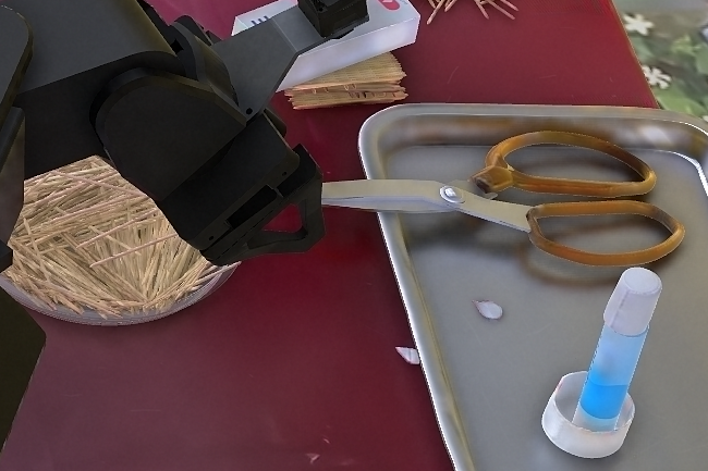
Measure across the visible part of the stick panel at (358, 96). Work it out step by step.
Real size: about 6.7 cm
Edge pixels: (289, 98), (406, 96)
Apparent size = sqrt((406 - 289)^2 + (98 - 96)^2) = 117 px
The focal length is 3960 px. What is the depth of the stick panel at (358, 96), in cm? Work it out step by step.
Depth = focal length * real size / apparent size = 3960 * 6.7 / 117 = 226.8 cm
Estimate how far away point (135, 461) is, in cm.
193.1
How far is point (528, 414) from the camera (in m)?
2.02
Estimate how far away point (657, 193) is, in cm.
217.8
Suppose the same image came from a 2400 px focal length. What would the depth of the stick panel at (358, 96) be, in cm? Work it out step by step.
Depth = focal length * real size / apparent size = 2400 * 6.7 / 117 = 137.4 cm
